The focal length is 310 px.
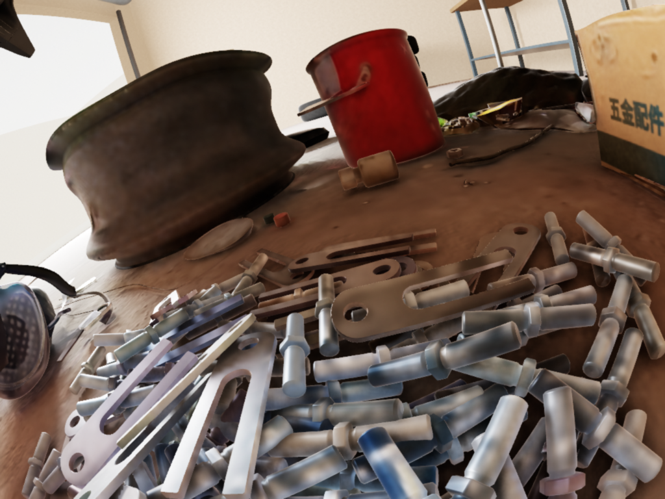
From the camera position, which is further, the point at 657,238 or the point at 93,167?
the point at 93,167

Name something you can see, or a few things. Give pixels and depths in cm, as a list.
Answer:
- silver forked plate [255,360]: 11.5 cm

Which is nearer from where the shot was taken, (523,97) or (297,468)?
(297,468)

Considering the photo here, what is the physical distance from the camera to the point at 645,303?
0.253 feet

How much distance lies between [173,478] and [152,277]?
1.021ft

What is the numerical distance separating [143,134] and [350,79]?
0.26 metres

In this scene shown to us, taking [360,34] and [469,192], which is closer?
[469,192]

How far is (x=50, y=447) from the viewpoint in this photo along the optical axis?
112 mm

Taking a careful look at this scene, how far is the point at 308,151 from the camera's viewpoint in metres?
0.79

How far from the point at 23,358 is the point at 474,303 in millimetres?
346

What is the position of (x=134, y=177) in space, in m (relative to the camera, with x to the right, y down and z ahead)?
(-0.246, -0.089, 0.325)

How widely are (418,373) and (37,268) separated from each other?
323 millimetres

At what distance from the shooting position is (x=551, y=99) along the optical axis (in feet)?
1.25

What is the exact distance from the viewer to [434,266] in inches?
6.84

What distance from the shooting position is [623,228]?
0.434 feet

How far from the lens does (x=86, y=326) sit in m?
0.22

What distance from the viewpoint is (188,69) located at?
0.30 metres

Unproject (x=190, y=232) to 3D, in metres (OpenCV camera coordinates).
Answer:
(-0.186, -0.022, 0.380)
